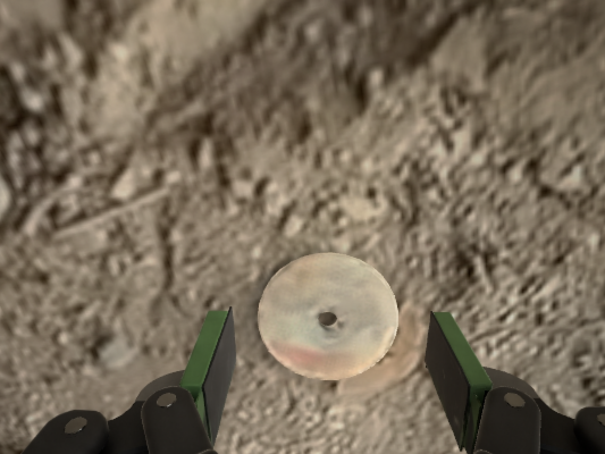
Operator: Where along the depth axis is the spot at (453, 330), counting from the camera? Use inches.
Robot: 4.8 in from the camera.
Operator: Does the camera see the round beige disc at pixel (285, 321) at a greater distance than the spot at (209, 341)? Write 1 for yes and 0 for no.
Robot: 1
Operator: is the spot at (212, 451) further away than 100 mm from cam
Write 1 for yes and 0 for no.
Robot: 0
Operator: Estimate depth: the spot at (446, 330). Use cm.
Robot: Estimated at 12.2 cm.
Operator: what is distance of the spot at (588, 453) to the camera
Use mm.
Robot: Maybe 84 mm.
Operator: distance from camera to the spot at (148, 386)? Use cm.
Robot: Close to 10.8 cm.
